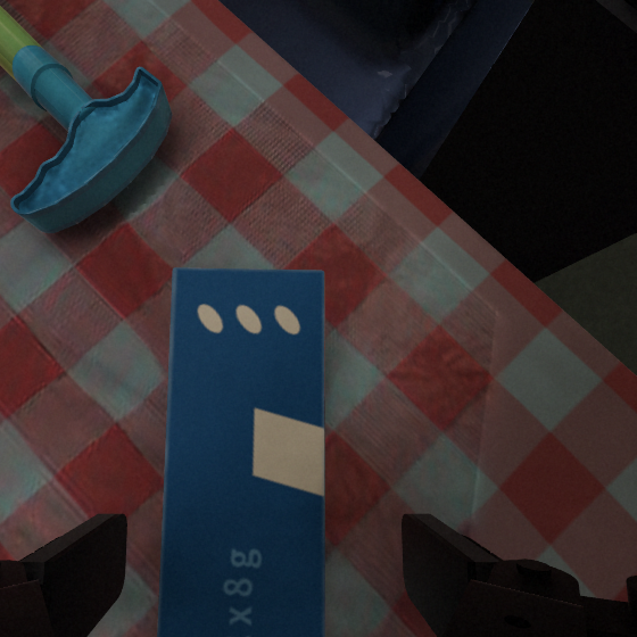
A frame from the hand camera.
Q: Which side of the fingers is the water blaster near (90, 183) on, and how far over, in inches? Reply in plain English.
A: Relative to the jaws, the side-to-side position of the water blaster near (90, 183) is 2.6 inches to the left.
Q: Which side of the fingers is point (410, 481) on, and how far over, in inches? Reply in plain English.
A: Relative to the jaws, the side-to-side position of point (410, 481) is 2.3 inches to the right.
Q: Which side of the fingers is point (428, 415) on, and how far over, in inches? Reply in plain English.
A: Relative to the jaws, the side-to-side position of point (428, 415) is 2.6 inches to the right.
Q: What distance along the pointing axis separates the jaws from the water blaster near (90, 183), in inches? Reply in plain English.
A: Looking down the gripper's axis, the fingertips are behind the water blaster near (90, 183) by 0.8 inches.
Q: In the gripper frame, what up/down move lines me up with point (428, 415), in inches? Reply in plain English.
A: For the arm to point straight at point (428, 415), its up/down shift in the end effector's frame is 1.4 inches up.
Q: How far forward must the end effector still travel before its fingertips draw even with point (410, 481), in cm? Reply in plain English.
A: The forward distance from the fingertips along the approach axis to point (410, 481) is 4.0 centimetres.
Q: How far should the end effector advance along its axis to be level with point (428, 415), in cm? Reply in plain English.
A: In the pointing direction, the distance still to close between the jaws and point (428, 415) is 4.1 centimetres.
